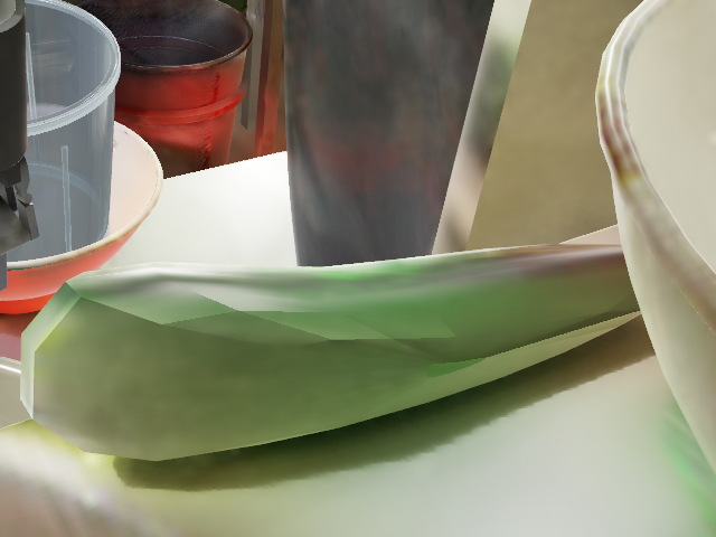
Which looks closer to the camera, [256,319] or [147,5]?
[256,319]

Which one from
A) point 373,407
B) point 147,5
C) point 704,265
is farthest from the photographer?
point 147,5

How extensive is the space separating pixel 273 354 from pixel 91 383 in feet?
0.118

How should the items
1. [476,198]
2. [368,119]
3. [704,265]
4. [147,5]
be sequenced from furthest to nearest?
[147,5] → [368,119] → [476,198] → [704,265]

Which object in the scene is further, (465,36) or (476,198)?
(465,36)

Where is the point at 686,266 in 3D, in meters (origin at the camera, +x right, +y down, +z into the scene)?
(0.051, 0.000, 0.158)

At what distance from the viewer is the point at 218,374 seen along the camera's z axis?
0.673 ft

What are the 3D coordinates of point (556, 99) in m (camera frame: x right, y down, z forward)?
(0.059, -0.050, 0.306)

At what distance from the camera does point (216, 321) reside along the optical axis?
0.658ft

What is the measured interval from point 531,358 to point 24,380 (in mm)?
120

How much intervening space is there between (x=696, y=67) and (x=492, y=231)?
0.254 ft

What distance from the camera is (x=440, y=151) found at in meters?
0.460

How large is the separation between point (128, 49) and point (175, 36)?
109 mm

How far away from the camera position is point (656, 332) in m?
0.189

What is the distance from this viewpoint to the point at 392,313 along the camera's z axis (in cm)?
22.6

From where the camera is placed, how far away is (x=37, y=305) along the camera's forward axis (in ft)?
2.351

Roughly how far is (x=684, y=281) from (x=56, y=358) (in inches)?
4.49

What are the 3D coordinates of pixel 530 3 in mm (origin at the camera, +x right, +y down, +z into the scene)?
(48, -73, 283)

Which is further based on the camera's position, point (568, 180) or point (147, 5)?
point (147, 5)

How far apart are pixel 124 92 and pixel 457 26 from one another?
1695 mm

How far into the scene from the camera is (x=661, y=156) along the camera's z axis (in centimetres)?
25.7

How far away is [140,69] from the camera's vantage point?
1.971m

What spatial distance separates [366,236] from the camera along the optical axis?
621 millimetres
